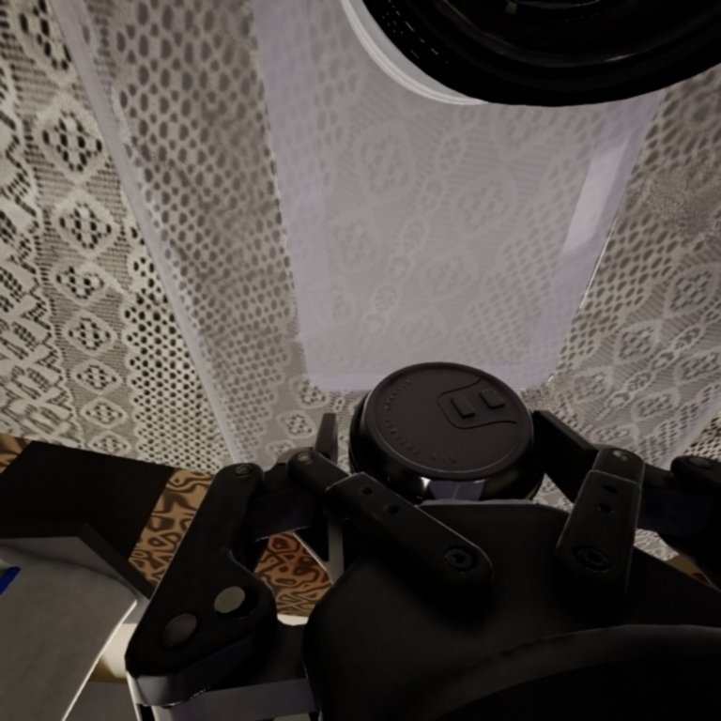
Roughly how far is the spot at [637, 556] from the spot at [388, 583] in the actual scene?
Taking depth into account, the spot at [637, 556] and the spot at [388, 583] are 5.4 centimetres apart.
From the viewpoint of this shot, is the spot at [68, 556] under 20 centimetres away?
no
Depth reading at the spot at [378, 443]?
Looking through the camera, the spot at [378, 443] is about 13.2 centimetres away.
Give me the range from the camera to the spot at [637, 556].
The camera sees the spot at [637, 556] at a depth of 7.4 centimetres.
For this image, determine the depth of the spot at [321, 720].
The spot at [321, 720] has a depth from the camera of 5.1 centimetres.
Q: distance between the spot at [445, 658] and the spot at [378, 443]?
Straight-line distance, the spot at [445, 658] to the spot at [378, 443]: 7.9 centimetres.
